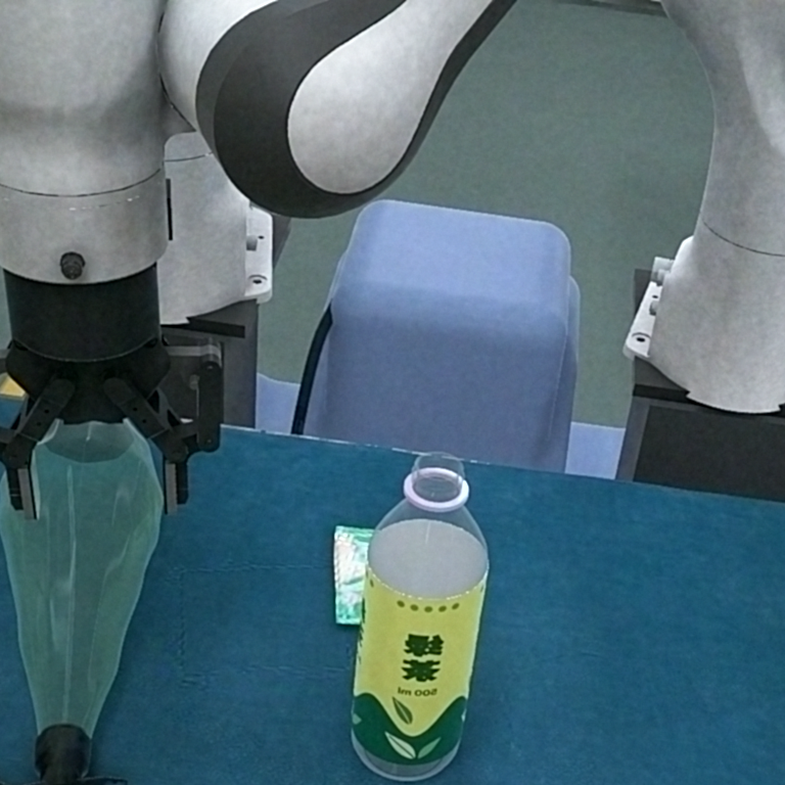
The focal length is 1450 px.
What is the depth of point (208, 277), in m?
1.209
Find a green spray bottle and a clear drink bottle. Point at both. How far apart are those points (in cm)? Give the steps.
Green spray bottle: at (116, 516), depth ≈ 90.4 cm
Clear drink bottle: at (415, 625), depth ≈ 77.4 cm
Offset in the image plane ≈ 20.3 cm
Depth offset = 90.4 - 77.4 = 13.0 cm
Distance = √(offset in the image plane² + depth offset²) = √(20.3² + 13.0²) = 24.1 cm
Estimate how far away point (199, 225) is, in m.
1.182
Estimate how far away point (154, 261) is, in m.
0.714
